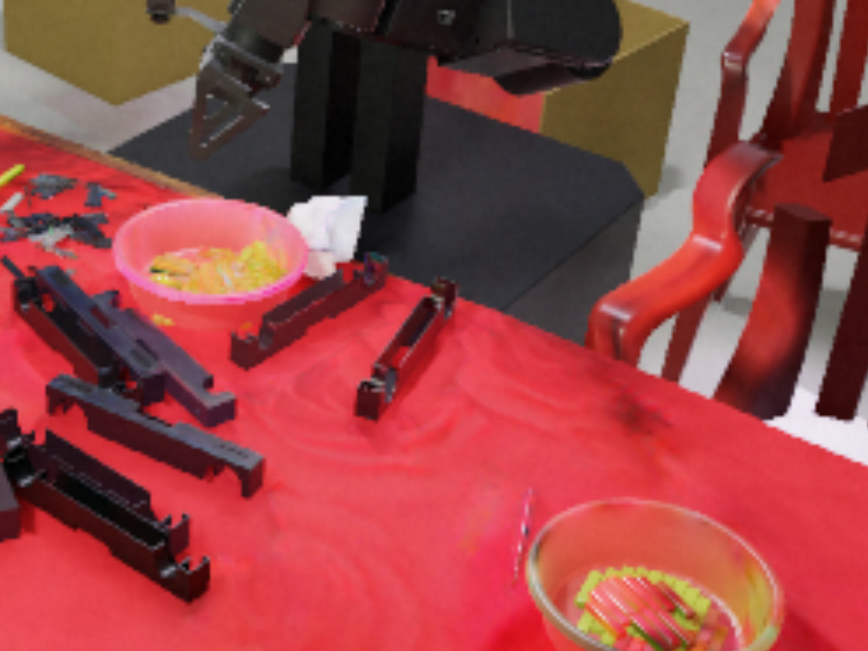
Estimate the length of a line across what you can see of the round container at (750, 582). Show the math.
True span ≈ 16.9 cm
Edges: (536, 598), (783, 598)
Apparent span = 783 - 536 = 247 px
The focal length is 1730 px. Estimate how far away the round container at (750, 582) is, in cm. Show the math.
Distance = focal length * true span / apparent span = 1730 * 16.9 / 247 = 118.4 cm
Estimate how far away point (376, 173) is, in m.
2.171
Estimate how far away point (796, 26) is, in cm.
225.6
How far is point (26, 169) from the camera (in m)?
1.744
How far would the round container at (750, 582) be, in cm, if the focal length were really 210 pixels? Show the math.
Distance = focal length * true span / apparent span = 210 * 16.9 / 247 = 14.4 cm
